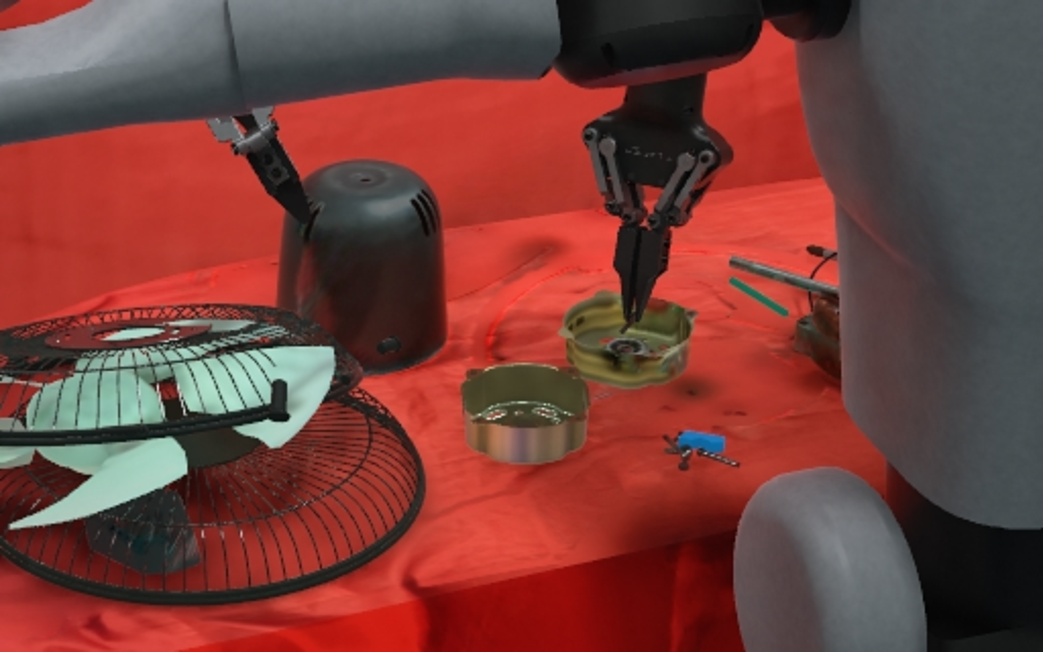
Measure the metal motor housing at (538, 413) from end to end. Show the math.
Actual span ≈ 7.6 cm
Endpoints: (462, 413), (588, 413)
Apparent span = 588 - 462 = 126 px
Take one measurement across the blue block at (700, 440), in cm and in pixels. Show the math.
Actual span ≈ 2.8 cm
Endpoints: (678, 437), (724, 445)
Apparent span = √((724 - 678)² + (445 - 437)²) = 47 px
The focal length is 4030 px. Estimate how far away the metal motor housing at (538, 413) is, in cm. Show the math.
Depth = focal length × actual span / apparent span = 4030 × 7.6 / 126 = 243.1 cm
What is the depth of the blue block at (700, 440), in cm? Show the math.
Depth = focal length × actual span / apparent span = 4030 × 2.8 / 47 = 240.1 cm
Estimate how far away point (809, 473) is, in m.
2.039
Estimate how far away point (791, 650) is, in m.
2.032
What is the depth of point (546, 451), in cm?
242.3
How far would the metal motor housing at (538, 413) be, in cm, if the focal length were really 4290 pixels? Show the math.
Depth = focal length × actual span / apparent span = 4290 × 7.6 / 126 = 258.8 cm
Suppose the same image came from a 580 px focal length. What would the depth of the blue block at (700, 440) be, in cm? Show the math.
Depth = focal length × actual span / apparent span = 580 × 2.8 / 47 = 34.6 cm
